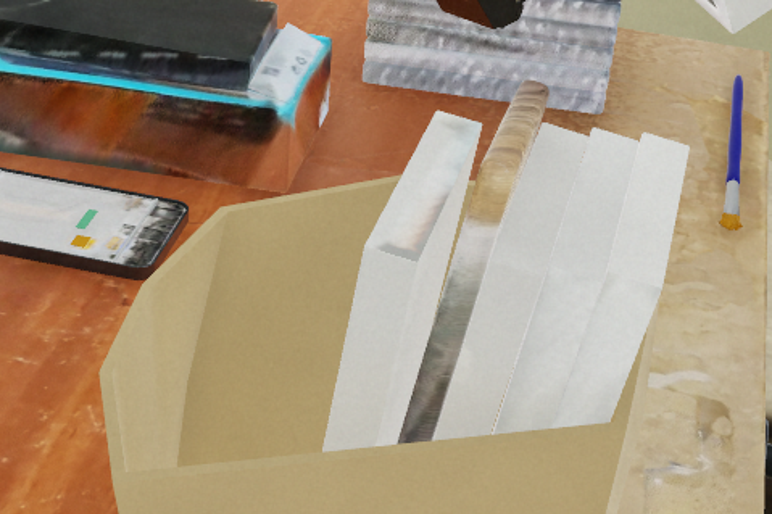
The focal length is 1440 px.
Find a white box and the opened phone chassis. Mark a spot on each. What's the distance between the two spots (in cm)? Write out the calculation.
White box: pixel (524, 237), depth ≈ 39.4 cm
Opened phone chassis: pixel (132, 219), depth ≈ 72.2 cm
Difference in the image plane ≈ 16.5 cm
Depth difference = 72.2 - 39.4 = 32.8 cm
Total distance = sqrt(difference in the image plane^2 + depth difference^2) = sqrt(16.5^2 + 32.8^2) = 36.7 cm
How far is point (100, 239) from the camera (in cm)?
70.5
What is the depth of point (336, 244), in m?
0.502
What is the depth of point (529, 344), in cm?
39.7
